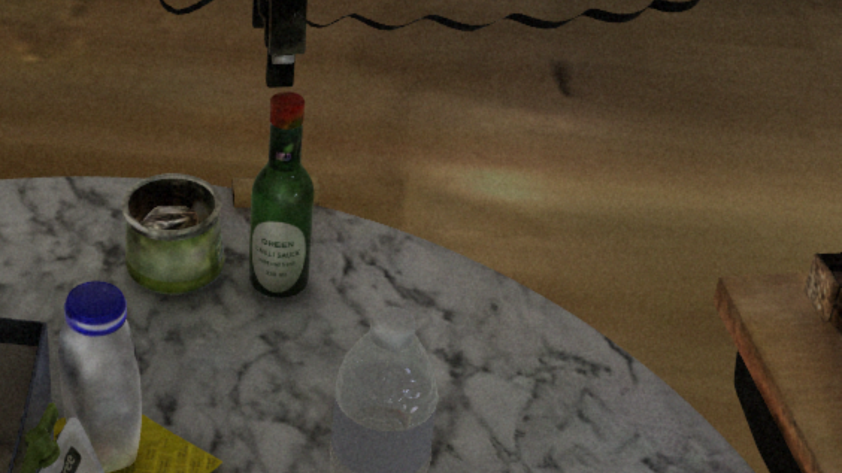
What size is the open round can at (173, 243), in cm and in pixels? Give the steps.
Physical size ≈ 10.1 cm
Edge pixels: (170, 173), (176, 293)
Size in the image = √((176 - 170)² + (293 - 173)²) = 120 px
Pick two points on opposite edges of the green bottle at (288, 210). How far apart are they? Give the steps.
Physical size ≈ 4.8 cm
Edge pixels: (250, 209), (313, 211)
Size in the image = √((313 - 250)² + (211 - 209)²) = 63 px
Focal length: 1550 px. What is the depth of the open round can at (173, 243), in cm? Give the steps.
Distance = focal length · physical size / size in the image = 1550 · 10.1 / 120 = 130.5 cm
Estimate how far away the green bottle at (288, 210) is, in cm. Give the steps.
Distance = focal length · physical size / size in the image = 1550 · 4.8 / 63 = 118.1 cm
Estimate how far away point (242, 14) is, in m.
3.096
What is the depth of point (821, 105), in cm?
288.0
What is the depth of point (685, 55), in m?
3.013
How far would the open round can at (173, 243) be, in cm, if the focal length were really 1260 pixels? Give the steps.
Distance = focal length · physical size / size in the image = 1260 · 10.1 / 120 = 106.0 cm
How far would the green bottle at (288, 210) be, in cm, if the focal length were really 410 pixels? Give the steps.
Distance = focal length · physical size / size in the image = 410 · 4.8 / 63 = 31.2 cm
